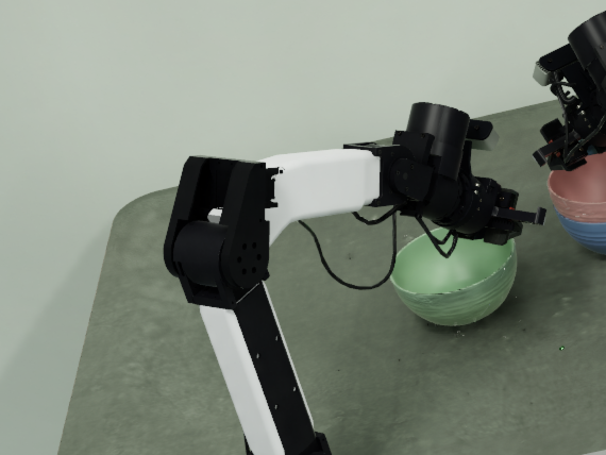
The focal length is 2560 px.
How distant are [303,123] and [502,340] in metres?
0.59

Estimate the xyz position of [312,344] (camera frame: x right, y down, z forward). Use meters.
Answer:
(0.010, 0.136, 2.969)

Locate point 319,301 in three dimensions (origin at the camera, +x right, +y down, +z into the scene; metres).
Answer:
(0.020, 0.088, 3.046)

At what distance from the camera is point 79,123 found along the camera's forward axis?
3359mm

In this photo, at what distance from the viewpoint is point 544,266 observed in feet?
9.74

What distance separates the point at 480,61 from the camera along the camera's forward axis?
129.11 inches

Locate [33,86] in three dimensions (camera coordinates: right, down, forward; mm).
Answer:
(-349, -183, 3334)

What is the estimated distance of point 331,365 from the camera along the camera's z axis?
2.92 meters

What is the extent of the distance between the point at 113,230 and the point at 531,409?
805 mm

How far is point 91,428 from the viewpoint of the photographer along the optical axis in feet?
9.69

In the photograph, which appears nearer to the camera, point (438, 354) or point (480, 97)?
point (438, 354)

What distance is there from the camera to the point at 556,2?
323.0 centimetres

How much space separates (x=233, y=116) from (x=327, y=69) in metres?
0.14

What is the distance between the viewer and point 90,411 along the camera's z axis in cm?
298.5

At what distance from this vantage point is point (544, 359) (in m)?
2.81

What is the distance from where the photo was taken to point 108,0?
3263 millimetres

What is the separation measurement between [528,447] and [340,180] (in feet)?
1.24

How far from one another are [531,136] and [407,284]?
0.38 metres

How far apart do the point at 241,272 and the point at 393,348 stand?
55.6 cm
